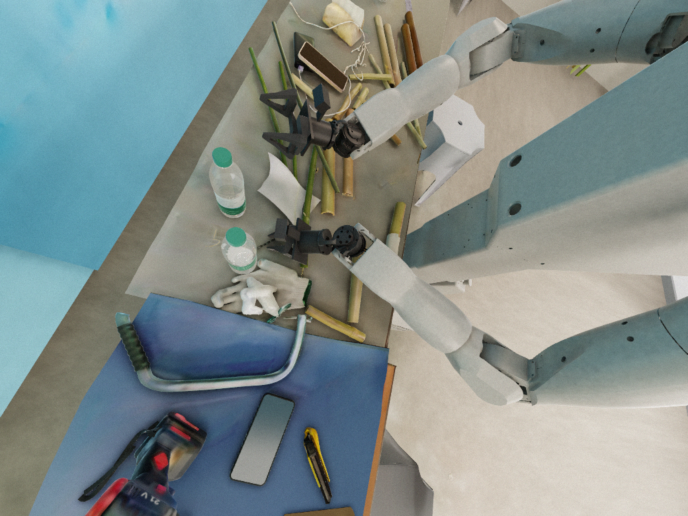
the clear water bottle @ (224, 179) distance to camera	17 in
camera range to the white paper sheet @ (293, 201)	26 in
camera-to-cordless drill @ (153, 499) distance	11 in
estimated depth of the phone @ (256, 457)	19 in
